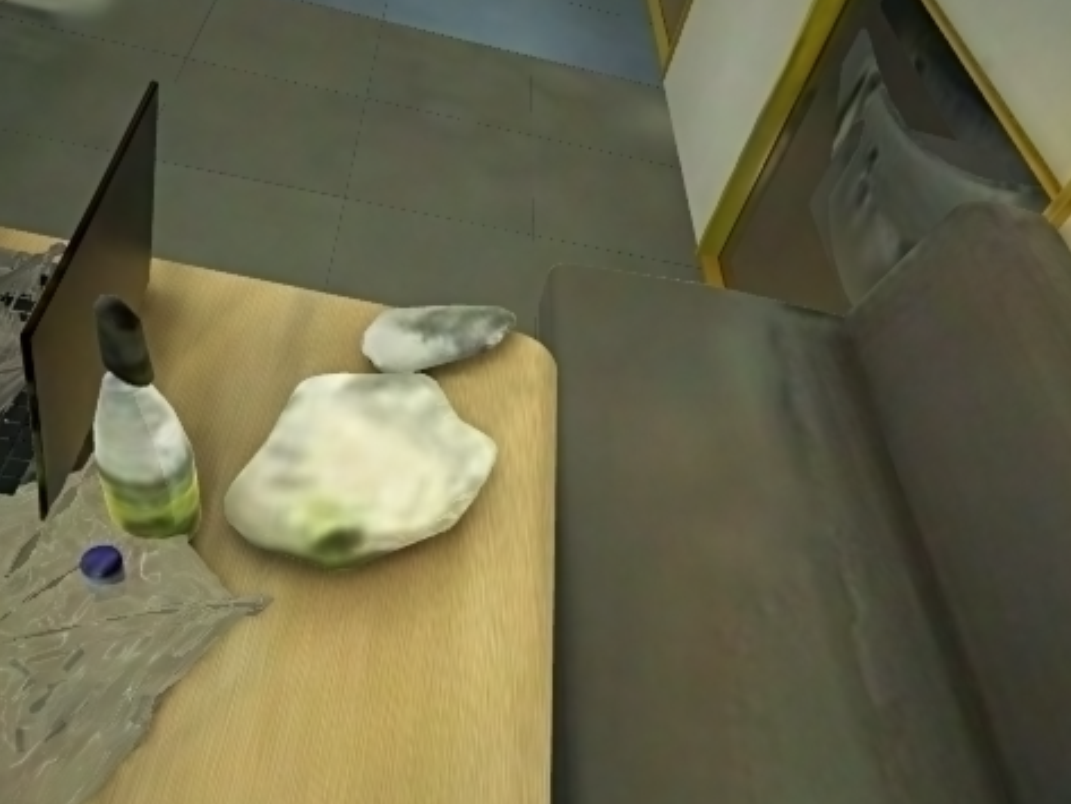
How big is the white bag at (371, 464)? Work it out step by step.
True size ~ 19.3 cm
Edge pixels: (305, 561), (430, 378)
Apparent size = sqrt((430 - 305)**2 + (561 - 378)**2) = 222 px
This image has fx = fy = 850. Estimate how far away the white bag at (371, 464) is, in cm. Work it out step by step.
Distance from the camera = focal length * true size / apparent size = 850 * 19.3 / 222 = 73.9 cm
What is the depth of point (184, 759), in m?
0.581
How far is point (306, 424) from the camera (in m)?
0.692
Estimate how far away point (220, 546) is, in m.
0.682
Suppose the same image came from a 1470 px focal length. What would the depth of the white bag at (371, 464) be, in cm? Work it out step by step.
Distance from the camera = focal length * true size / apparent size = 1470 * 19.3 / 222 = 127.8 cm
